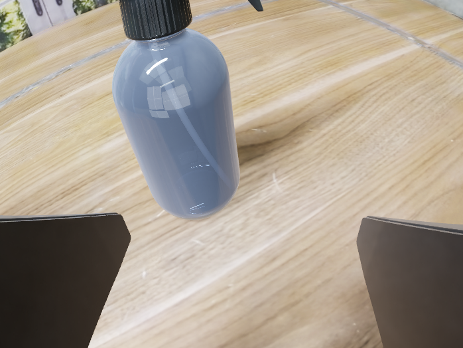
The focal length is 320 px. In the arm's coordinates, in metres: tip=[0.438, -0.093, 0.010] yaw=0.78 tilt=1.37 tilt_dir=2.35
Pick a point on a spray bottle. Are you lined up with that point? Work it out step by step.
Spray bottle: at (176, 111)
Going straight down, the gripper lands at: (254, 313)
Offset right in the image ≈ -0.032 m
Offset up in the image ≈ 0.057 m
Image right, in the arm's axes = (cos(yaw), sin(yaw)) = (cos(0.78), sin(0.78)) = (0.711, 0.703)
Image up, in the arm's axes = (-sin(yaw), cos(yaw)) = (-0.703, 0.711)
Move = offset right × image right + offset up × image up = -0.032 × (0.711, 0.703) + 0.057 × (-0.703, 0.711) = (-0.063, 0.018) m
Target = tip + move = (0.438, -0.093) + (-0.063, 0.018) = (0.375, -0.075) m
Distance to move = √((-0.063)² + 0.018²) = 0.066 m
Lined up (within 0.02 m)? 0.066 ≥ 0.02, so no
